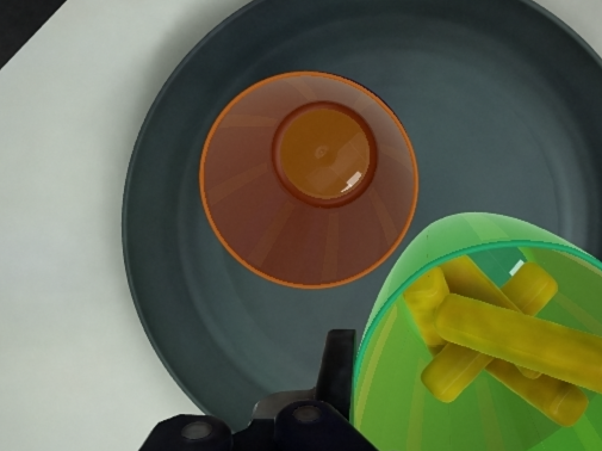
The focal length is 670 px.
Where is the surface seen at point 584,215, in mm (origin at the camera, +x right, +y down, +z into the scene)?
(142, -5, 327)

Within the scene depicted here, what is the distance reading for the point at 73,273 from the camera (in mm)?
371

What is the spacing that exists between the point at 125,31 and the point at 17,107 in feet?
0.226

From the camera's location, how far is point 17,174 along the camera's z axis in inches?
14.23

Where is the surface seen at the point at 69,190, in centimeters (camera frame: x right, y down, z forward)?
(-11.9, -1.8, 36.0)

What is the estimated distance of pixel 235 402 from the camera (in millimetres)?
353

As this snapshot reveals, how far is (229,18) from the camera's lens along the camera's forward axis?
0.294 m

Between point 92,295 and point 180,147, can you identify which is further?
point 92,295

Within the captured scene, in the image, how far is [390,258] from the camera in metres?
0.344

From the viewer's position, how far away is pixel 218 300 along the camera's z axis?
35.9 cm

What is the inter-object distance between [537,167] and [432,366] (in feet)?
0.531

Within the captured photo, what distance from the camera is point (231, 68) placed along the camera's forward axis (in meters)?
0.324

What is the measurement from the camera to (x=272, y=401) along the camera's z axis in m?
0.135

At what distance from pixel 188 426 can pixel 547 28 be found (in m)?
0.243

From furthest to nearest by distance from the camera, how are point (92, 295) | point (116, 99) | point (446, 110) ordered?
point (92, 295)
point (116, 99)
point (446, 110)

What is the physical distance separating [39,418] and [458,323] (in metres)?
0.299
